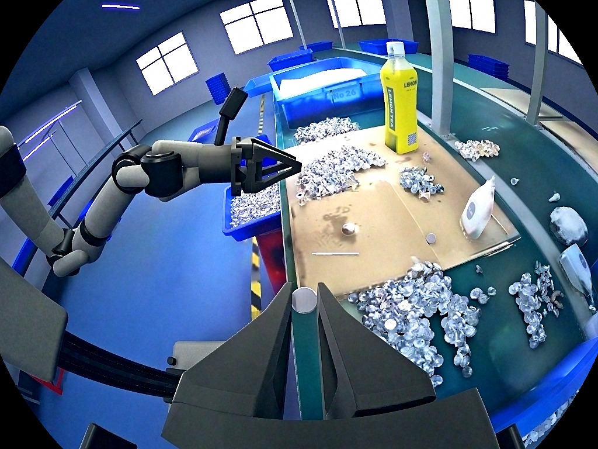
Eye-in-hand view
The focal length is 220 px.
the blue crate at (267, 225) / the yellow drink bottle at (392, 75) distance: 58.9 centimetres.
the blue crate at (267, 225) or point (421, 301) farther away: The blue crate at (267, 225).
estimated depth of point (327, 312): 7.5 centimetres.
